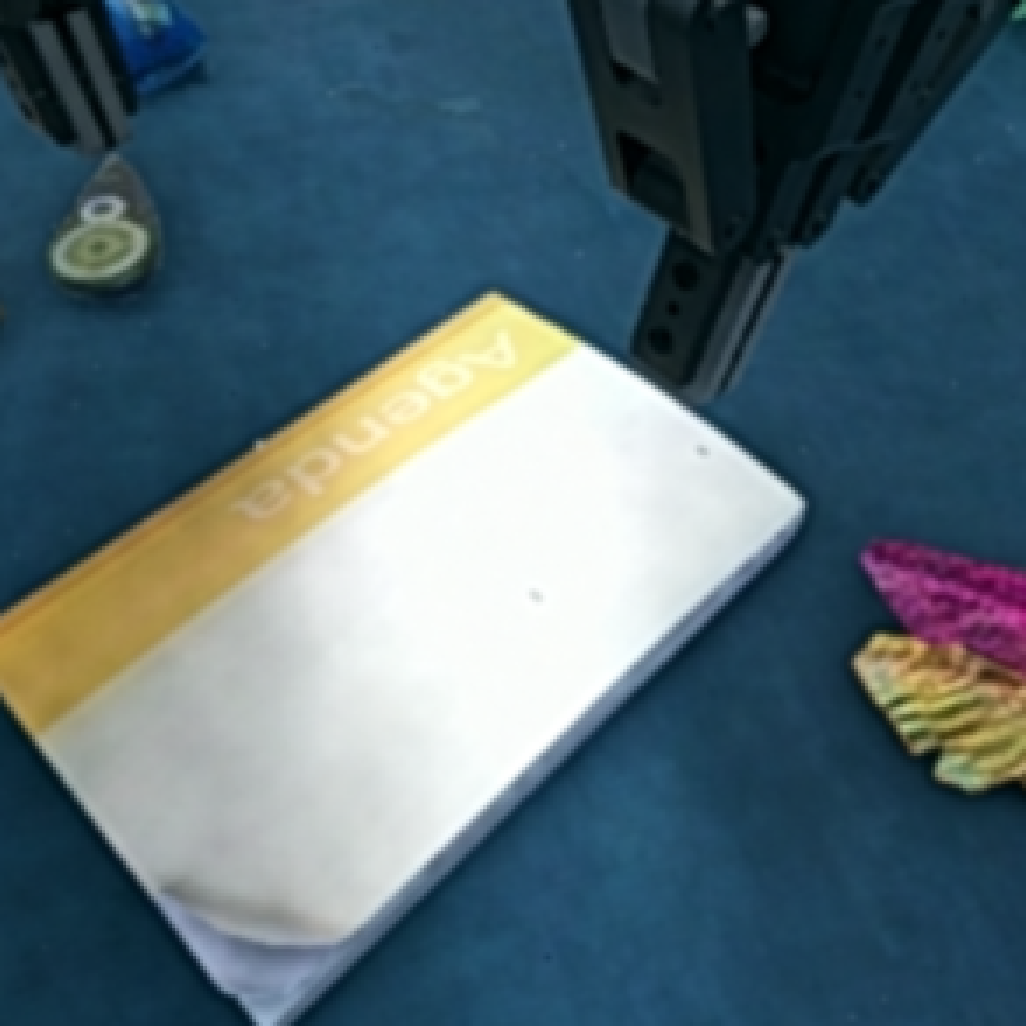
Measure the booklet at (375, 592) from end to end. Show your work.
True size ~ 20.9 cm
Opposite edges: (112, 846), (616, 362)
Apparent size = sqrt((616 - 112)**2 + (846 - 362)**2) = 699 px
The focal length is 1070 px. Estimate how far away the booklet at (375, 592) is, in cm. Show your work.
Depth = focal length * true size / apparent size = 1070 * 20.9 / 699 = 32.0 cm
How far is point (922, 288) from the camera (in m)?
0.408
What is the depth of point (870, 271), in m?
0.414
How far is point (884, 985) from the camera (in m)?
0.256
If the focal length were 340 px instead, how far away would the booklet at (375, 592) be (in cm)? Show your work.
Depth = focal length * true size / apparent size = 340 * 20.9 / 699 = 10.2 cm
